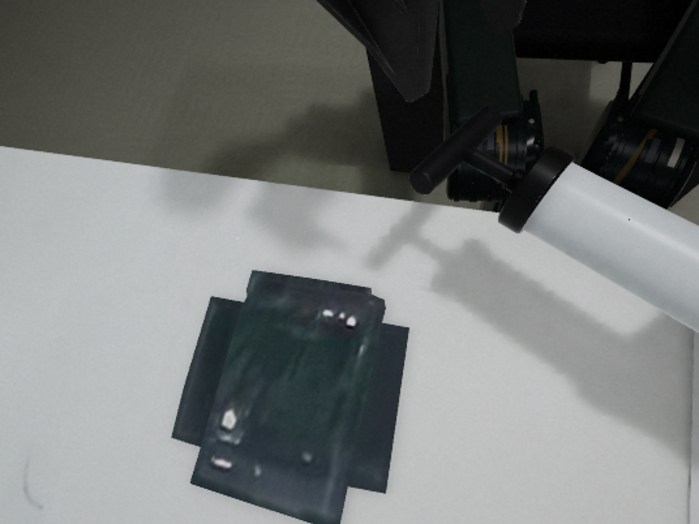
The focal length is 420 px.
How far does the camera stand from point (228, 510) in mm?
268

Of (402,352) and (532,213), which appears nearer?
(532,213)

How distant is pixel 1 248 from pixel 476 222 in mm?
425

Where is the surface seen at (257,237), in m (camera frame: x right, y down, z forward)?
(-0.073, -0.019, 0.325)

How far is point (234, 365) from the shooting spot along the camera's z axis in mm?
294

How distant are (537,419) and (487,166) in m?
0.149

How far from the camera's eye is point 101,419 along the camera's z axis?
303 mm

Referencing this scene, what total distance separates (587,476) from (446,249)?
149 mm

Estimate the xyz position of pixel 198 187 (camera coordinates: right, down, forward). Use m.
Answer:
(-0.130, -0.065, 0.352)

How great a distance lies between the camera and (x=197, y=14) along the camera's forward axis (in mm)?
1517

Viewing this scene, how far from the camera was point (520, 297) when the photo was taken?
0.276 m

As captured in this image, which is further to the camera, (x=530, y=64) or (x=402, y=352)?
(x=530, y=64)

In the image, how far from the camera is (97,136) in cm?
142.9

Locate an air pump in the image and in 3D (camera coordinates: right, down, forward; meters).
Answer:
[676,274], at (0.127, 0.005, 0.175)

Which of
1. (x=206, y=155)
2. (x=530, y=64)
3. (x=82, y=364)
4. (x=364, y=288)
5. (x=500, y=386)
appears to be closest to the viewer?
(x=500, y=386)

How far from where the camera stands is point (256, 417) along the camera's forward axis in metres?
0.280

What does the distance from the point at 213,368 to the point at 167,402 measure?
43 millimetres

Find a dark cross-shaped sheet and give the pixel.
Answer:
(262, 413)

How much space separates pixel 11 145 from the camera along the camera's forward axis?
59.31 inches
